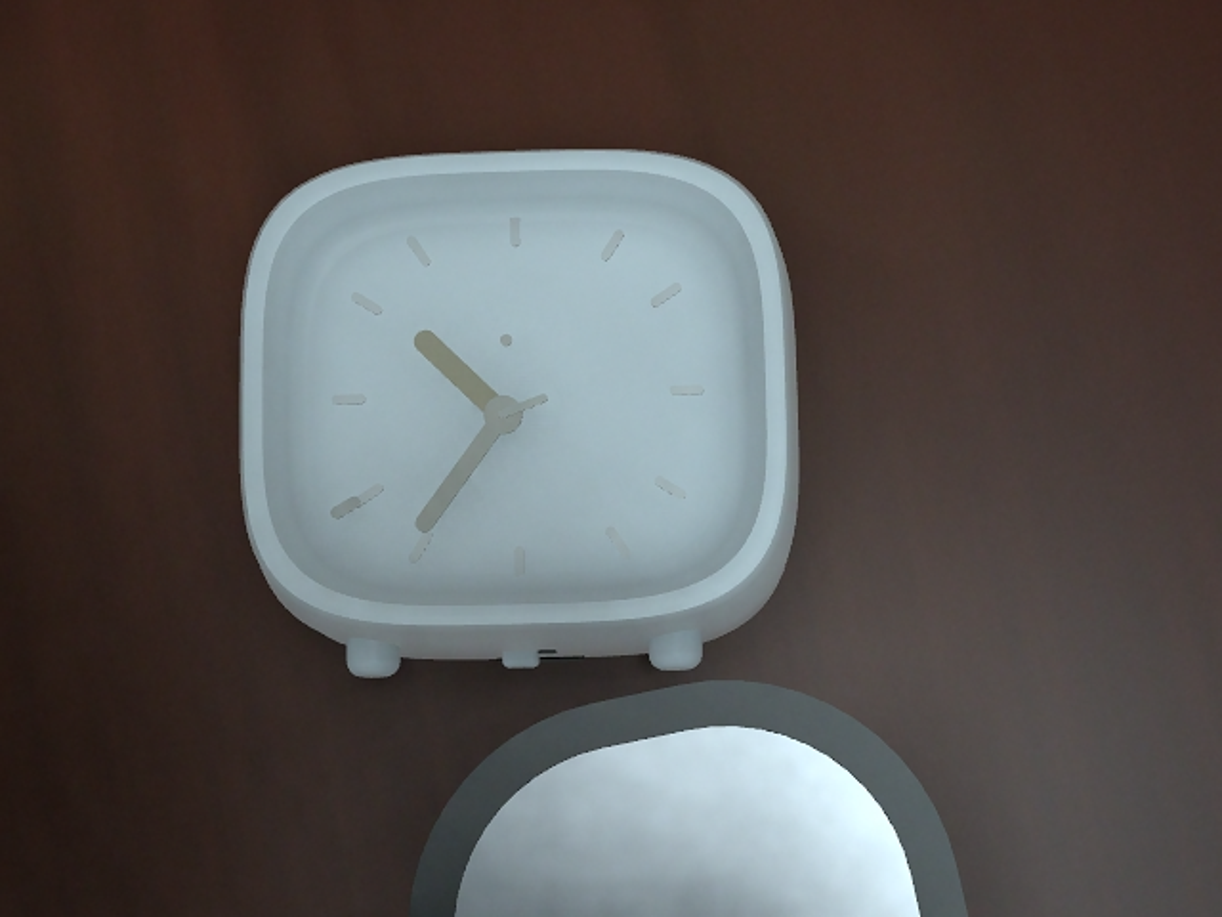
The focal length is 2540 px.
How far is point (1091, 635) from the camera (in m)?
0.44
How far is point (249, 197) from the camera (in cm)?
46.1
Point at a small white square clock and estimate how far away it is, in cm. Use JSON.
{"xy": [634, 470], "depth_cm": 41.8}
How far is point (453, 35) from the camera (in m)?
0.46
